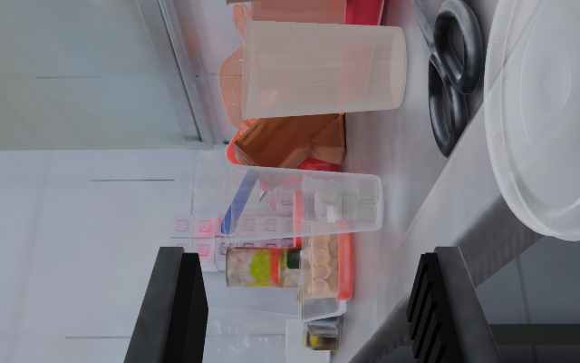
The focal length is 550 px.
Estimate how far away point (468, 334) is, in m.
0.092
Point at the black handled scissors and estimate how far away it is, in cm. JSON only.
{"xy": [445, 59], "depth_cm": 30.0}
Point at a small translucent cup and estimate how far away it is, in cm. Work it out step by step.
Location: (287, 71)
Edge pixels: (242, 69), (406, 69)
Size in the image = 406 − 242 = 164 px
Actual size ≈ 13.0 cm
Distance from the camera = focal length × actual size ÷ size in the image = 550 × 13.0 ÷ 164 = 43.6 cm
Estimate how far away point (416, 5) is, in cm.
38.6
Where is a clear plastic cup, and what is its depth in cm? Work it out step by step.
Location: (309, 202)
Edge pixels: (222, 203), (384, 203)
Size in the image = 384 − 222 = 162 px
Actual size ≈ 16.1 cm
Distance from the camera = focal length × actual size ÷ size in the image = 550 × 16.1 ÷ 162 = 54.7 cm
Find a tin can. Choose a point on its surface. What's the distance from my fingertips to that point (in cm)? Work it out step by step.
Where the fingertips would meet: pixel (308, 277), depth ≈ 11.3 cm
Tin can: pixel (266, 259), depth ≈ 109.8 cm
Forward = object depth − fingertip depth = 109.8 − 11.3 = 98.5 cm
Right of the fingertips ≈ -5.0 cm
Down from the fingertips ≈ 13.7 cm
Distance = √(forward² + right² + down²) = √(98.5² + (-5.0)² + 13.7²) = 99.6 cm
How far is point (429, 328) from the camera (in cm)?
9.9
